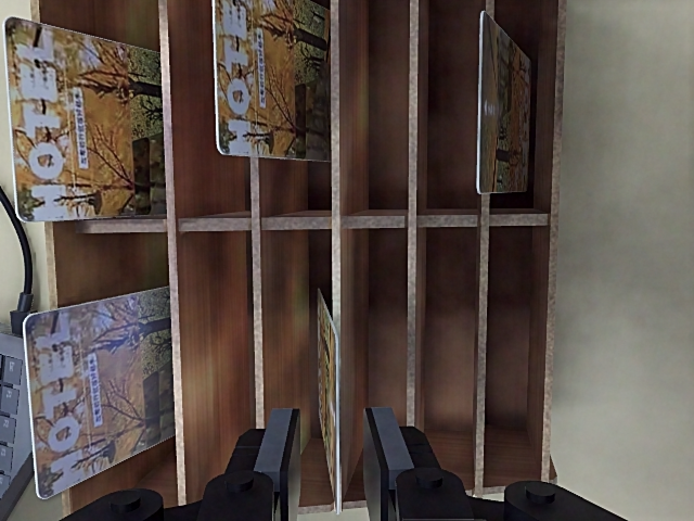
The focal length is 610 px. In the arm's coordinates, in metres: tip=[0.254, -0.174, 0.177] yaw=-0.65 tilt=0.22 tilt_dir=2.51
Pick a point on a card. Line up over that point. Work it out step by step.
Card: at (126, 401)
Spot straight below the gripper: (388, 338)
Gap right in the image ≈ -0.076 m
Gap up in the image ≈ -0.005 m
Image right, in the arm's axes = (cos(yaw), sin(yaw)) = (cos(-0.65), sin(-0.65)) = (0.796, -0.605)
Image up, in the arm's axes = (-sin(yaw), cos(yaw)) = (0.605, 0.796)
Move = gap right × image right + gap up × image up = -0.076 × (0.796, -0.605) + (-0.005) × (0.605, 0.796) = (-0.064, 0.042) m
Goal = tip + move = (0.254, -0.174) + (-0.064, 0.042) = (0.190, -0.132) m
Length of the move = √((-0.064)² + 0.042²) = 0.077 m
Already lined up (within 0.02 m)? 0.077 ≥ 0.02, so no
